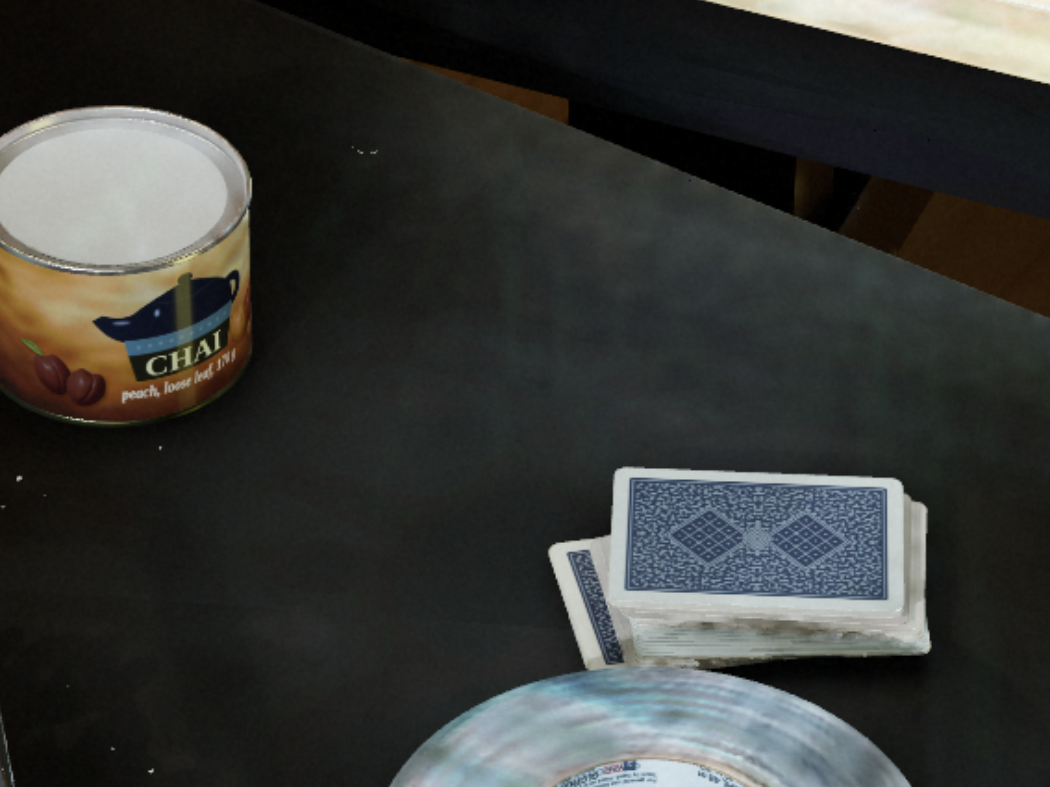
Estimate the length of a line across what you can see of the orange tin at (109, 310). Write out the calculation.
Physical span ≈ 10.6 cm
Edges: (109, 106), (109, 427)
Apparent span = 427 - 106 = 321 px
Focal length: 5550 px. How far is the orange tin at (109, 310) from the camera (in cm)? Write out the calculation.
Depth = focal length · physical span / apparent span = 5550 · 10.6 / 321 = 183.3 cm
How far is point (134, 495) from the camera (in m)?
1.70
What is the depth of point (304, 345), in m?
1.76
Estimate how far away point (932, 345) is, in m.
1.78
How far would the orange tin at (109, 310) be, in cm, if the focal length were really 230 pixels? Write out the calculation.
Depth = focal length · physical span / apparent span = 230 · 10.6 / 321 = 7.6 cm
